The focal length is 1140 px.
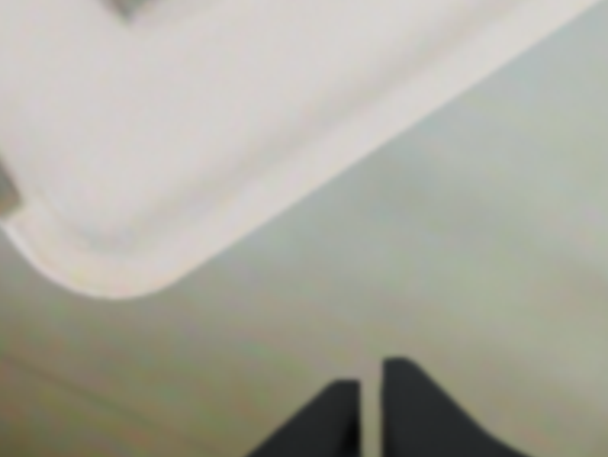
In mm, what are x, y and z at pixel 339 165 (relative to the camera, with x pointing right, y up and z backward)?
(13, 23, -429)

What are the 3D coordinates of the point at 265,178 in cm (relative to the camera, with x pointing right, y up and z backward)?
(-1.4, 1.8, -42.6)

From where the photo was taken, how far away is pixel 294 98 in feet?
1.400

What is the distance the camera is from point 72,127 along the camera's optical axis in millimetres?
420

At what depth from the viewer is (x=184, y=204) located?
42.9 cm

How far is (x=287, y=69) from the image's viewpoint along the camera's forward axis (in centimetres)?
42.5

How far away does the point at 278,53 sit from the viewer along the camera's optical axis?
1.392 ft

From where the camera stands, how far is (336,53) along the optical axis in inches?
16.79

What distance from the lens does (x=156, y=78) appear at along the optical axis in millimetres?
421

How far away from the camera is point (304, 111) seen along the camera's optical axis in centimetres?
43.0

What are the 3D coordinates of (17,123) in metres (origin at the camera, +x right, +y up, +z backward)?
(-0.101, 0.036, -0.421)

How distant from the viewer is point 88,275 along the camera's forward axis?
1.390ft
